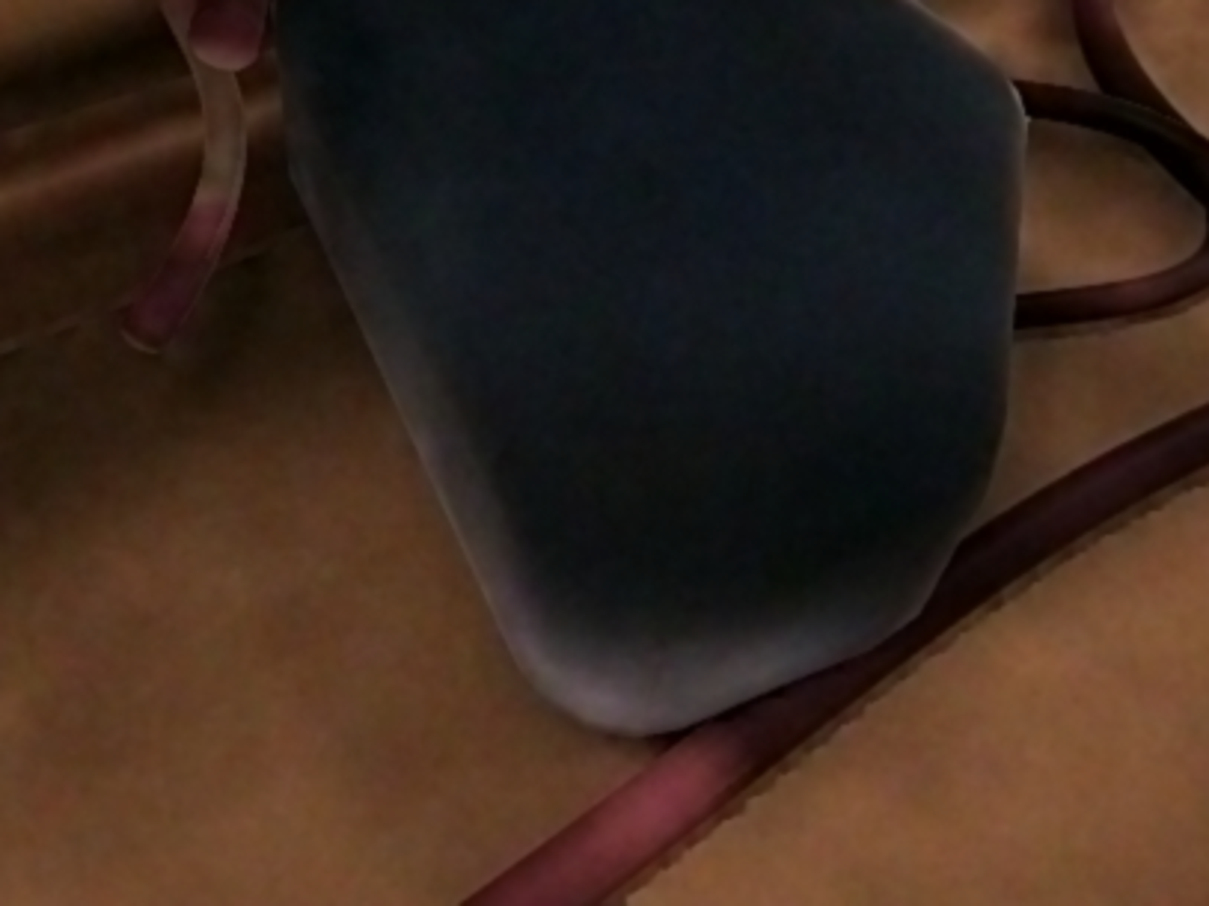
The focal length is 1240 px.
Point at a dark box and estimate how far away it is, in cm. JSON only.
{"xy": [803, 366], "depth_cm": 20.1}
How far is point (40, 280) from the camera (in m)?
0.30
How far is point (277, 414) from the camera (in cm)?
28.3
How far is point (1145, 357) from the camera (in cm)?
32.0
